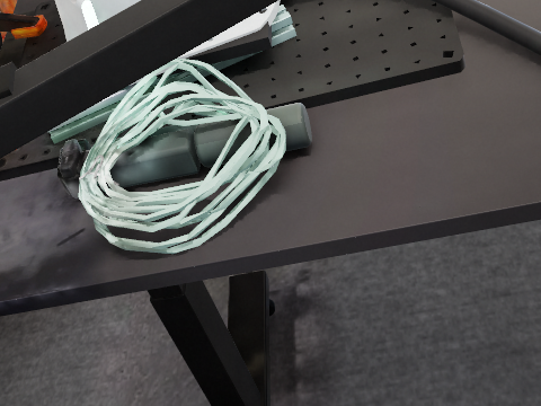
the spot at <117, 78> range from camera (centimeters) ... 34.6
distance camera to the spot at <176, 303> (centimeters) ... 116.8
nearer to lens (the spot at <538, 106> / the spot at <362, 341>) ... spot at <538, 106>
